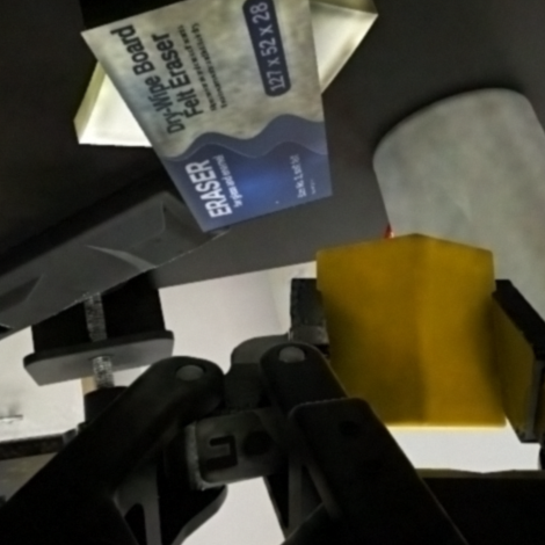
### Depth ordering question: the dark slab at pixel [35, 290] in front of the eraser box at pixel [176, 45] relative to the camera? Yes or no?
No.

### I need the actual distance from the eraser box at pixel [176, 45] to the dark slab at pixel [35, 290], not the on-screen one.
0.195m.

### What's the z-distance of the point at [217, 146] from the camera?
0.213m.

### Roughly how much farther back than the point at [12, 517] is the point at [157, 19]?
0.067m.

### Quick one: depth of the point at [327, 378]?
0.119m.

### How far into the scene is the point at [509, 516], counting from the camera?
0.092m.

